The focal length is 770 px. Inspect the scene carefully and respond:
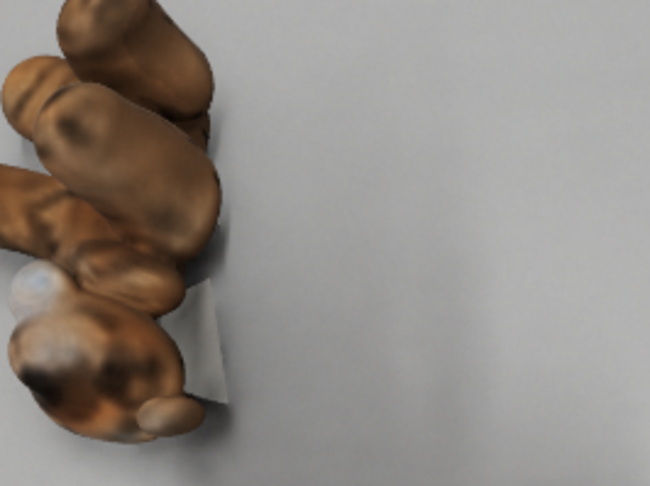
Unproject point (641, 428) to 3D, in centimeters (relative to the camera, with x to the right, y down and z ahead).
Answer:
(10.8, 6.2, 24.1)

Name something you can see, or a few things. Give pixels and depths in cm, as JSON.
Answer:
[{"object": "brown striped plush toy", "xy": [116, 157], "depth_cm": 19.3}]

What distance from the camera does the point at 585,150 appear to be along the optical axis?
0.926 ft

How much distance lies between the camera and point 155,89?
22.0 cm

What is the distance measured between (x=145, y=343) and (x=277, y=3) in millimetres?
165

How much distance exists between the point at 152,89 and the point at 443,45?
5.13 inches

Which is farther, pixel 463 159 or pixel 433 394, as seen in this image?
pixel 463 159

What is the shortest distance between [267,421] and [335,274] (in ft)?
0.181

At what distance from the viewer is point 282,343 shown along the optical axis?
25.4 centimetres

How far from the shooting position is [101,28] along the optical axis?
0.635 ft

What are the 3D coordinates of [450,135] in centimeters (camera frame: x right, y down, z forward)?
(4.6, -4.1, 28.4)

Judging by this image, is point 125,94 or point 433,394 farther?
point 433,394

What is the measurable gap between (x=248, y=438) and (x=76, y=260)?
0.260 feet

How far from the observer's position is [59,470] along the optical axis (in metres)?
0.238

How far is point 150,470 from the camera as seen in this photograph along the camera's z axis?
0.238 metres

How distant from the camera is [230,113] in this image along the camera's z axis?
0.288m

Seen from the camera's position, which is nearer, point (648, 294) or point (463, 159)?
point (648, 294)

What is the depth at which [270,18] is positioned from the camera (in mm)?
306
